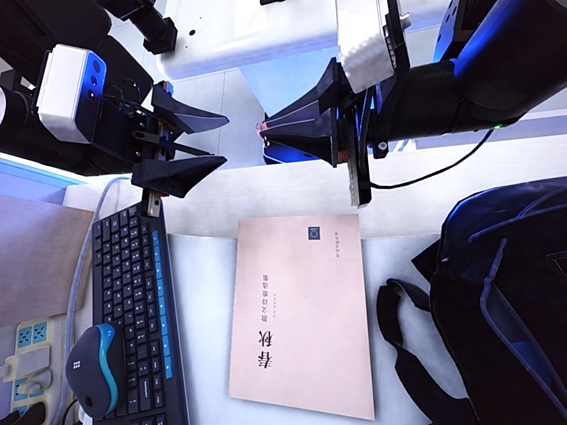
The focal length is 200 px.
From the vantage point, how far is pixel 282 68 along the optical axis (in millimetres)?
647

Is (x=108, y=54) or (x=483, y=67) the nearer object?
(x=483, y=67)

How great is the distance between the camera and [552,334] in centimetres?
12.2

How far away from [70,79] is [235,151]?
1205mm

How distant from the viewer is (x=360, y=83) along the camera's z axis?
107 mm

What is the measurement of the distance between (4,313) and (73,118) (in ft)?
1.318

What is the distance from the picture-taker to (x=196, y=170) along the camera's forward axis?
0.236 m

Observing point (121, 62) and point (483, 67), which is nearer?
point (483, 67)

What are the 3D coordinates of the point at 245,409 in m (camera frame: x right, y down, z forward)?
(-0.048, 0.248, 0.250)

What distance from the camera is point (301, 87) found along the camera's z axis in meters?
0.718

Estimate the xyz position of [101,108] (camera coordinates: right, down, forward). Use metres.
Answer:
(-0.166, -0.095, 0.181)

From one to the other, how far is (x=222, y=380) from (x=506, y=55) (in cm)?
39.8

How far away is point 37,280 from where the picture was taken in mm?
351

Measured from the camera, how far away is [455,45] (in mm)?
156

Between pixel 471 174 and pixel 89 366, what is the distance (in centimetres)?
57.5

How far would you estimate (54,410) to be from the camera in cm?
34.6

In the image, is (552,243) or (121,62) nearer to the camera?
(552,243)

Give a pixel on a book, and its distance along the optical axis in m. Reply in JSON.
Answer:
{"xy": [275, 318], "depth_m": 0.247}
